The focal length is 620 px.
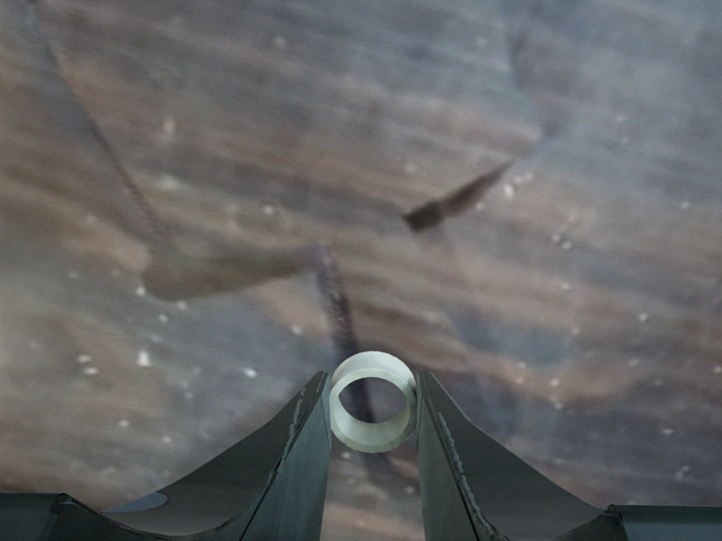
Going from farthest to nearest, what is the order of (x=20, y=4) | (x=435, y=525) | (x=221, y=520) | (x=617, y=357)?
(x=617, y=357) → (x=20, y=4) → (x=435, y=525) → (x=221, y=520)

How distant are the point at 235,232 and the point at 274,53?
1.87 inches

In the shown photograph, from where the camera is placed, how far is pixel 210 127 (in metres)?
0.160

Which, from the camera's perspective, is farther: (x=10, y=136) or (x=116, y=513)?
(x=10, y=136)

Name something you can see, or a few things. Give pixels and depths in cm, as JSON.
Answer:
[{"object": "pipe ring", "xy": [380, 432], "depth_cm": 14.9}]

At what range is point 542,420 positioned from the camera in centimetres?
18.0

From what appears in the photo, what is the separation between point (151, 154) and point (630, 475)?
16.5 cm

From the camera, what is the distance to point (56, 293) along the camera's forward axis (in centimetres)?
17.4

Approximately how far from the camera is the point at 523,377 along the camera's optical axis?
177mm

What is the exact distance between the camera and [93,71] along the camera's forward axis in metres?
0.157

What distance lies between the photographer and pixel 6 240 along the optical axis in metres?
0.170

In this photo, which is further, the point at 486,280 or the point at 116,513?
the point at 486,280

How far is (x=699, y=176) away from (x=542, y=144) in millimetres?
41

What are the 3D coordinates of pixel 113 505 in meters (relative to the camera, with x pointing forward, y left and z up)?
(0.193, 0.077, -0.073)

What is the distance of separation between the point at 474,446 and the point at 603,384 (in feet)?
0.324

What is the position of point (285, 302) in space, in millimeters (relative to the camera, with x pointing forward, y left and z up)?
(173, 21, -9)

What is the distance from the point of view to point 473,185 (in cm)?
16.2

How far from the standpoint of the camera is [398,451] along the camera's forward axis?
0.185 metres
